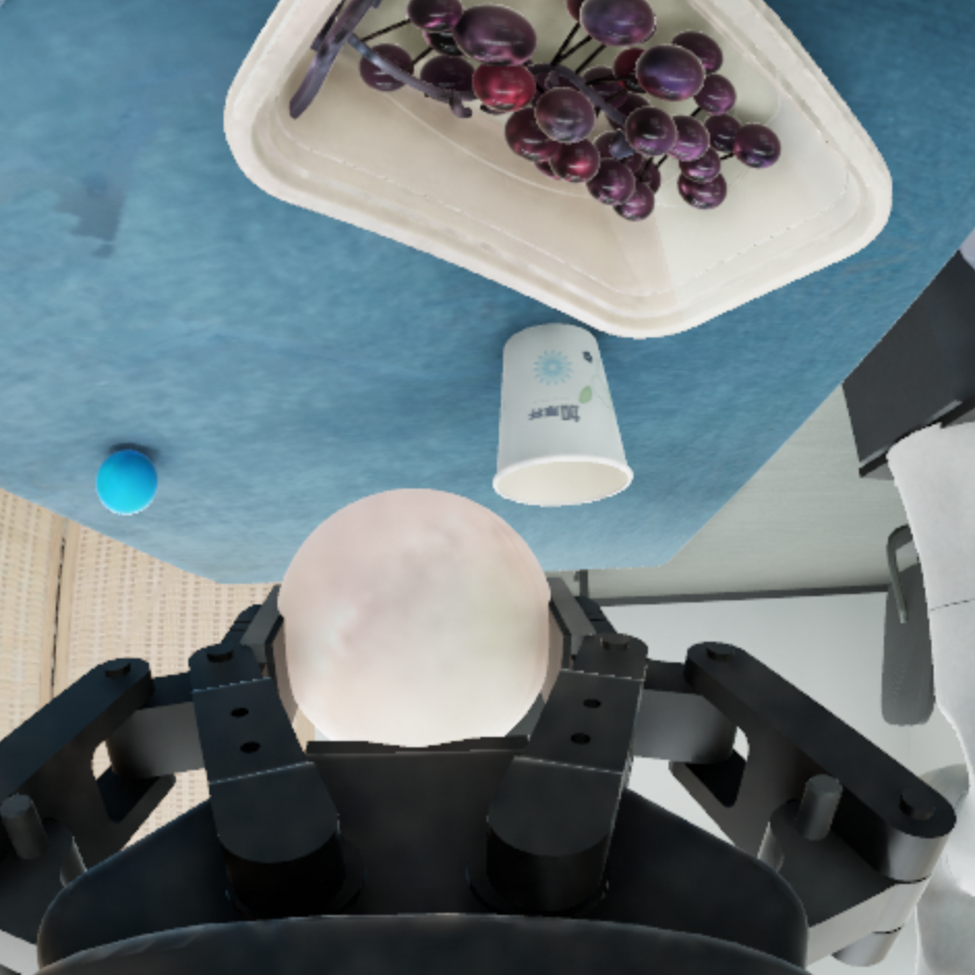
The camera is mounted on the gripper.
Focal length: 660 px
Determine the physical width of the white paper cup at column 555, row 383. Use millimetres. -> Approximately 58 millimetres.
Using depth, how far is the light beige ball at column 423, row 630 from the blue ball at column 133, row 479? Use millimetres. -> Approximately 407 millimetres.
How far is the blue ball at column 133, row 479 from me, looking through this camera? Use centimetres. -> Approximately 45 centimetres.
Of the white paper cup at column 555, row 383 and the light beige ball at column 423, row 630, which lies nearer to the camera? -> The light beige ball.
